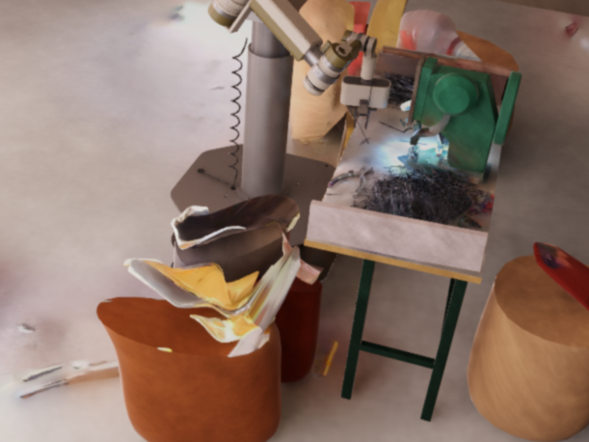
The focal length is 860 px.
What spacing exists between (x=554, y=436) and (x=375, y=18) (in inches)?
91.85

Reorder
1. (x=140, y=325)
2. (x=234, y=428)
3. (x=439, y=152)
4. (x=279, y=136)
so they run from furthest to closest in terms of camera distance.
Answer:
1. (x=279, y=136)
2. (x=439, y=152)
3. (x=234, y=428)
4. (x=140, y=325)

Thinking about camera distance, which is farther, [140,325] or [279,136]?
[279,136]

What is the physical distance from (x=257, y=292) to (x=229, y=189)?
769mm

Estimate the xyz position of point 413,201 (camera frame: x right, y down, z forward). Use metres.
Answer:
(0.344, -0.057, 2.533)

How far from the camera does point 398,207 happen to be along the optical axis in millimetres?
2494

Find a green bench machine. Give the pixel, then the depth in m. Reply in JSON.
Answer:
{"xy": [458, 96], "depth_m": 2.547}

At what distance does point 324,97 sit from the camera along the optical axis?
4.113 m

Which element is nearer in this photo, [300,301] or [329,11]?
[300,301]

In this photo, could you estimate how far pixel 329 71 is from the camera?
2.296m

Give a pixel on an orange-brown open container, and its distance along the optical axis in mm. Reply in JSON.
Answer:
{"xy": [199, 375], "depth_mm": 2412}

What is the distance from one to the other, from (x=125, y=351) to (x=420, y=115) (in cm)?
114.1

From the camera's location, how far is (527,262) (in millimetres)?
2851

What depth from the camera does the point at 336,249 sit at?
95.36 inches

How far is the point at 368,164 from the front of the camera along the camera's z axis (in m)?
2.774

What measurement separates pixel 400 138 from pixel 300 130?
4.456 feet

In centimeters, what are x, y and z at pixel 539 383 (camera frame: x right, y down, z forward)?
(74.2, 49.4, 264.3)

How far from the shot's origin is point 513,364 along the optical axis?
265.8cm

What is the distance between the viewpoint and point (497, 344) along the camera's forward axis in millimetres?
2685
